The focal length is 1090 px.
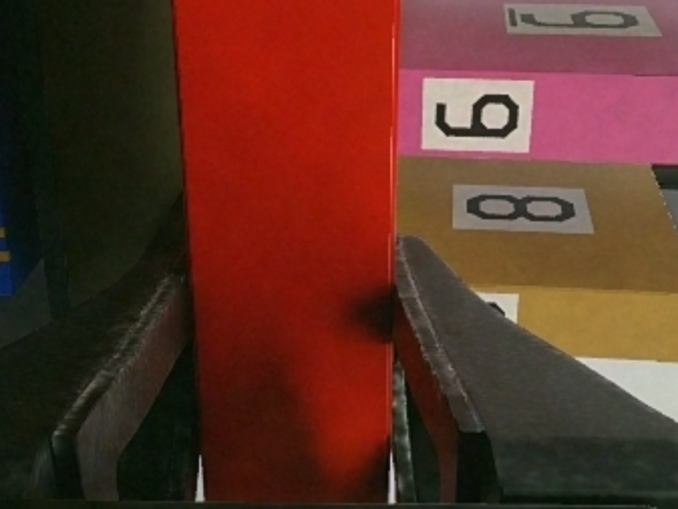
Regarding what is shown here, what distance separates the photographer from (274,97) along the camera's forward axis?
12.6 cm

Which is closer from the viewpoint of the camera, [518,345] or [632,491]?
[632,491]

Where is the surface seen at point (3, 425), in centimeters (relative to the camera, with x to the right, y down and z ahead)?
(-2.9, 1.5, 9.4)

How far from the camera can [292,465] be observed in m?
0.150

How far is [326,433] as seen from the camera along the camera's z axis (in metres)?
0.147

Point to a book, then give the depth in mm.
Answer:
[628,49], 311 mm

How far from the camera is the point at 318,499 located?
0.152 m

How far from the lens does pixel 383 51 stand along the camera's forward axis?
0.404ft

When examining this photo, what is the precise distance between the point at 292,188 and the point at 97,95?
229 mm

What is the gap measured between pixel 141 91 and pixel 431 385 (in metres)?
0.305

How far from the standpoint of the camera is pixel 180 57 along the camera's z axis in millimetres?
124

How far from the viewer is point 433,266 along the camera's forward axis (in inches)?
5.62

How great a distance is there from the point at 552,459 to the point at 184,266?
6.6 centimetres

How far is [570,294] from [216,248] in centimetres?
20.5

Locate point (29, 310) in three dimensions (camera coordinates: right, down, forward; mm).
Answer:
(-105, 19, 368)

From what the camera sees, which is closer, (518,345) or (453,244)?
(518,345)

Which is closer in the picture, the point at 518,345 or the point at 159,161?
the point at 518,345

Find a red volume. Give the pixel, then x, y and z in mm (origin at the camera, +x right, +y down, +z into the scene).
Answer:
[260,212], at (-10, -5, 132)

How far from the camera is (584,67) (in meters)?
0.296
